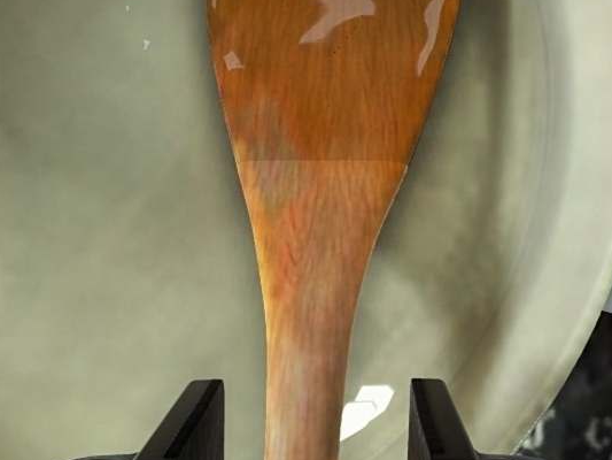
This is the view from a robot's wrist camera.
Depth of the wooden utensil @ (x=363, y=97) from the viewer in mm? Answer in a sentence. The depth is 181 mm.
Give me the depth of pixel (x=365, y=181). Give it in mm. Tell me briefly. Roughly 170 mm from the viewpoint.
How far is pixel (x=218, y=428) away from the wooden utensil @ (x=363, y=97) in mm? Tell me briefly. Estimated: 103 mm.
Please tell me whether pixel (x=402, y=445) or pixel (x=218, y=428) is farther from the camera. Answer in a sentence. That would be pixel (x=402, y=445).
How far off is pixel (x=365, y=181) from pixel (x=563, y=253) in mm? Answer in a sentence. That's roughly 53 mm.
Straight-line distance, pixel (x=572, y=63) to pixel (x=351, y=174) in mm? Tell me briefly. Roughly 67 mm in a straight line.
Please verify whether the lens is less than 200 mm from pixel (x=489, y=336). Yes.
